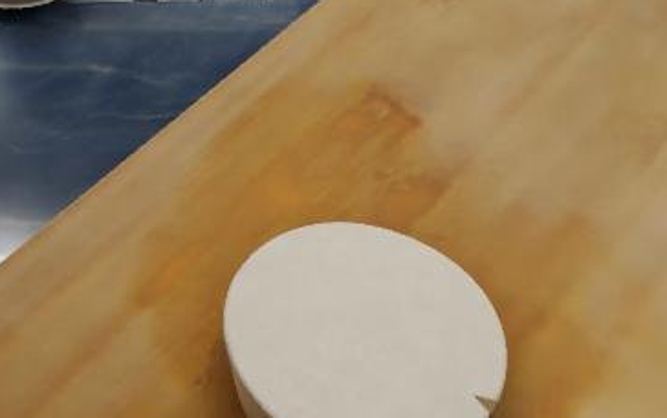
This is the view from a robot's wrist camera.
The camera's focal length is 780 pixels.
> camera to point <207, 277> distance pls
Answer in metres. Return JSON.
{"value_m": 0.203}
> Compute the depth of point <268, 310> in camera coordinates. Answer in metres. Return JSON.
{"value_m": 0.174}
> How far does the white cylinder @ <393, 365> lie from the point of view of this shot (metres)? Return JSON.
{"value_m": 0.166}
